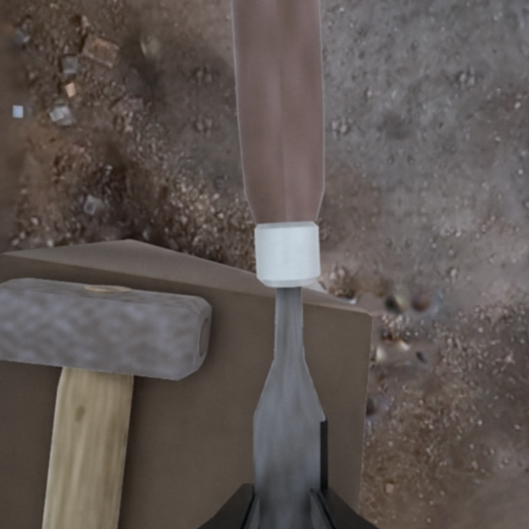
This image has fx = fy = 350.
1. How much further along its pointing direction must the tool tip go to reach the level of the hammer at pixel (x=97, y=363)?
3.5 centimeters
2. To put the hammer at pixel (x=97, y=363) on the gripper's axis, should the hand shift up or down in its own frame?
Up
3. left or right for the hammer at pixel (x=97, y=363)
Left
